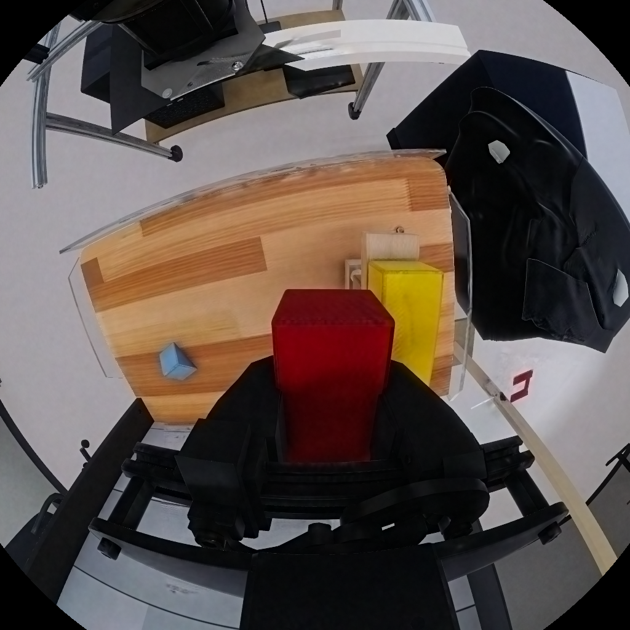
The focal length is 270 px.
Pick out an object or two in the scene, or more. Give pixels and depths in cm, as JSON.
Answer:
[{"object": "wooden plank block", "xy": [371, 241], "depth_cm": 12.8}, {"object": "blue triangular block", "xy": [178, 362], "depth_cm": 24.6}]

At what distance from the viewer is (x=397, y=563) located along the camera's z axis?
0.03 metres

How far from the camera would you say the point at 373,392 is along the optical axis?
6.8cm

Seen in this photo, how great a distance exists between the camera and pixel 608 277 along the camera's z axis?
8.86 inches

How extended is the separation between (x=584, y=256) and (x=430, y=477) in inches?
14.37

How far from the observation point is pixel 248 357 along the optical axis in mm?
263

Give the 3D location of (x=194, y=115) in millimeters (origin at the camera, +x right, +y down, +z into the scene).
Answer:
(-275, -455, 451)

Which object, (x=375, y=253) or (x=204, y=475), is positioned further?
(x=375, y=253)

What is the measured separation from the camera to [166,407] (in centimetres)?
29.2

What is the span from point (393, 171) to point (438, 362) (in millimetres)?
199

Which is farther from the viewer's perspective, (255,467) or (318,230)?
(318,230)

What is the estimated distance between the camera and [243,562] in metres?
0.03

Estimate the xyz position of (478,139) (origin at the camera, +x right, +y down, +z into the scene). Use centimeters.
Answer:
(21.5, -23.1, 25.4)

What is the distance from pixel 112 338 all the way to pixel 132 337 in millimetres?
35

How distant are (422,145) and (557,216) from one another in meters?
0.36

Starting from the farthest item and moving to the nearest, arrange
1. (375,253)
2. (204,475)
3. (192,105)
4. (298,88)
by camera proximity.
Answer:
(192,105) → (298,88) → (375,253) → (204,475)

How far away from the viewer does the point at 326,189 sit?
0.21m

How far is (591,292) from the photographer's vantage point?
0.24 m
